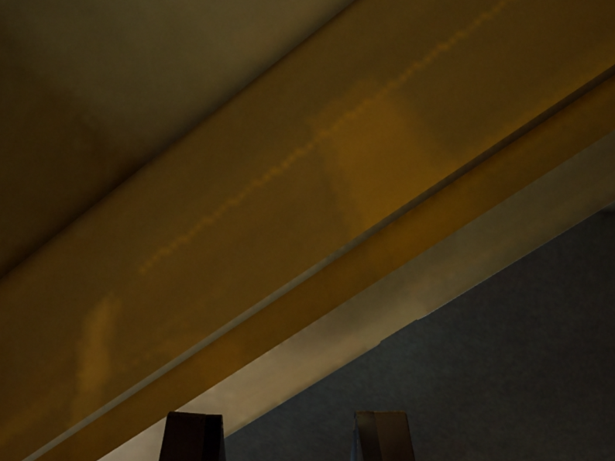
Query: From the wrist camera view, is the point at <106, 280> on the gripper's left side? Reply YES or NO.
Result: YES
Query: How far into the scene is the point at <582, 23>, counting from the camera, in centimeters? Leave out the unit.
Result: 11.5
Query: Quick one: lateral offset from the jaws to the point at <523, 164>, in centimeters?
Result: 3.6 to the right
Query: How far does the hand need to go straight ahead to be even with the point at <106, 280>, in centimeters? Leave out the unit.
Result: 7.8
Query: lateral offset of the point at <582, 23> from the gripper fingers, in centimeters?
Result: 5.1 to the right
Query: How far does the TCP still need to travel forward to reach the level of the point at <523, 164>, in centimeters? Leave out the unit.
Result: 2.9
